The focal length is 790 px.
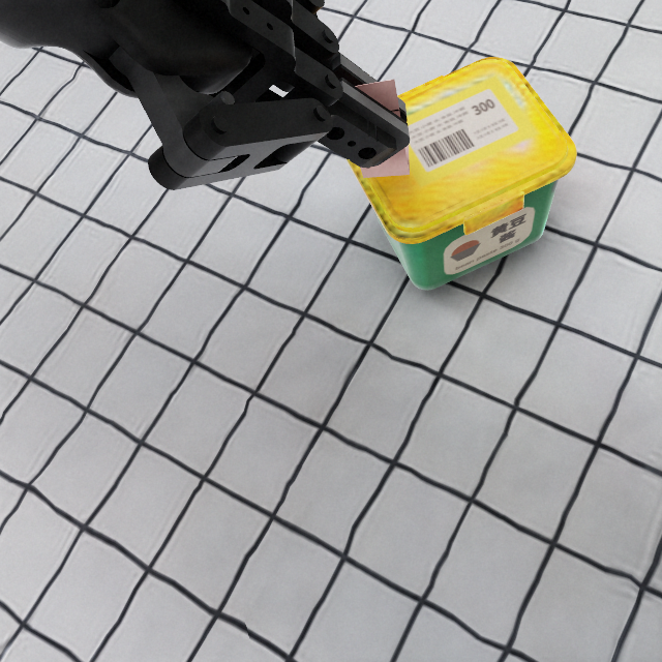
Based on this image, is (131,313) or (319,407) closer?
(319,407)

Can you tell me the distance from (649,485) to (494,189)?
14.1cm

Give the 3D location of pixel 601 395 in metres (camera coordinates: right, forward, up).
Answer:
(0.121, 0.353, -0.029)

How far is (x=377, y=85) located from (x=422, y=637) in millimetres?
218

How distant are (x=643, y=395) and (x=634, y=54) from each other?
7.85 inches

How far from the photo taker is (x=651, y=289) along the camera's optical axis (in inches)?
14.59

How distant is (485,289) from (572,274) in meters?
0.042

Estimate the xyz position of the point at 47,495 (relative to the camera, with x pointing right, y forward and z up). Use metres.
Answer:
(-0.137, 0.380, -0.080)

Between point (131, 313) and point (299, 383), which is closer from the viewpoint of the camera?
point (299, 383)

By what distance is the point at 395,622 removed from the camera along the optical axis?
329 mm

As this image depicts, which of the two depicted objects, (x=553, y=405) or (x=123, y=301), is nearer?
(x=553, y=405)

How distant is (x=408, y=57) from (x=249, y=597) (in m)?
0.311

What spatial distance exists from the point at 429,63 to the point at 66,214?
8.96 inches

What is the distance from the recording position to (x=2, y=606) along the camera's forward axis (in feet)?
1.181

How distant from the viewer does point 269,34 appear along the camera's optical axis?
0.233 meters

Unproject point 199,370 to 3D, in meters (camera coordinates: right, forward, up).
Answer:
(-0.066, 0.395, -0.020)

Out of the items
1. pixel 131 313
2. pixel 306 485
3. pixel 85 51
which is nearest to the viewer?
pixel 85 51

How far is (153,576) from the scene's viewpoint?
13.96 inches

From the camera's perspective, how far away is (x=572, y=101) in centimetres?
42.4

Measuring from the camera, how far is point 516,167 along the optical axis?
0.332 meters

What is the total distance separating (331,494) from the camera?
0.357 metres

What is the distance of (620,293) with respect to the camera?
0.373 metres

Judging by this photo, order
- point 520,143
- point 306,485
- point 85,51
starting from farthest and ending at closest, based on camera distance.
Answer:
point 306,485 → point 520,143 → point 85,51
